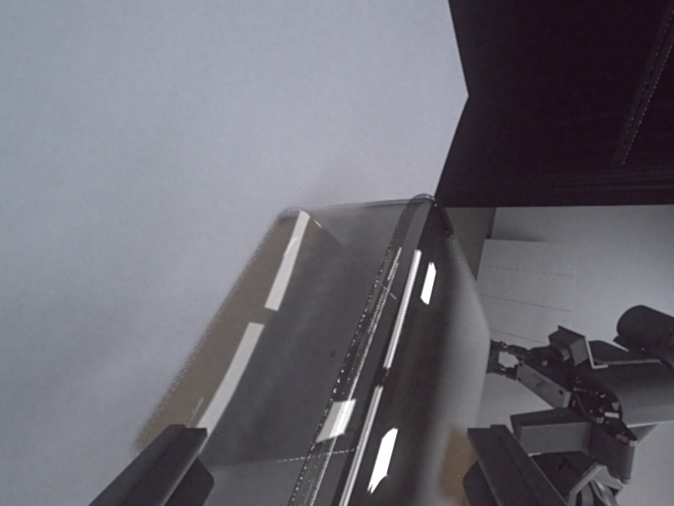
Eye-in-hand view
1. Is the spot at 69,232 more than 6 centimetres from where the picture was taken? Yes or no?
Yes
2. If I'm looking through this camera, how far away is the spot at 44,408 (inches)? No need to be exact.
The camera is 4 inches from the spot at 44,408.
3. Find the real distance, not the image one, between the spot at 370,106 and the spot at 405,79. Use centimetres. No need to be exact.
I'd say 8 centimetres.
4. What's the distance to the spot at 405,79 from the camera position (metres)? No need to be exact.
It's 0.26 metres away.
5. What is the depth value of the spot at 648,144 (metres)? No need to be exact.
About 0.94 metres.
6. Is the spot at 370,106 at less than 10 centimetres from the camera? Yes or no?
No
